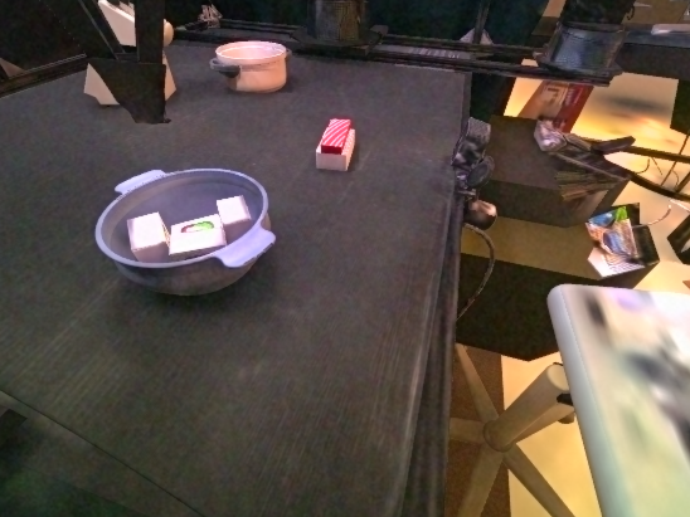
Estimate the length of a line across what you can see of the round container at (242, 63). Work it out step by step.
Physical size ≈ 12.1 cm
Opposite edges: (211, 67), (285, 67)
Size in the image = 285 − 211 = 74 px
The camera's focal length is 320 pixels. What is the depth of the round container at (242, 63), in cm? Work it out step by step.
Depth = focal length × physical size ÷ size in the image = 320 × 12.1 ÷ 74 = 52.3 cm
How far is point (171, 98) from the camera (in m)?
0.541
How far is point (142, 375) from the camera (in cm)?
20.5
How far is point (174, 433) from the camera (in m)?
0.182
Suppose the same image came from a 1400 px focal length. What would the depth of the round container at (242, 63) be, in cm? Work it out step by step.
Depth = focal length × physical size ÷ size in the image = 1400 × 12.1 ÷ 74 = 228.9 cm
